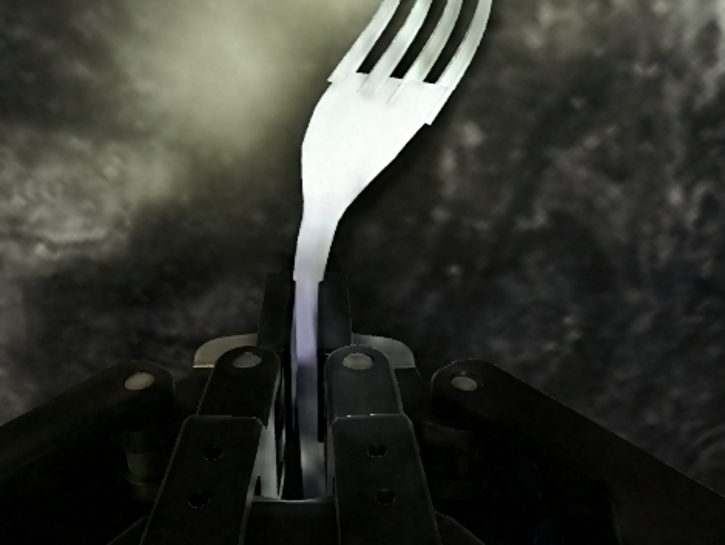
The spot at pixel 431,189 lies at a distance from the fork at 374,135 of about 2.4 centimeters.
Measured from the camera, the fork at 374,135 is 15.7 centimeters away.
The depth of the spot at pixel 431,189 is 17.4 centimeters.
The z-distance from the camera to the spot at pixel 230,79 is 16.1 centimeters.
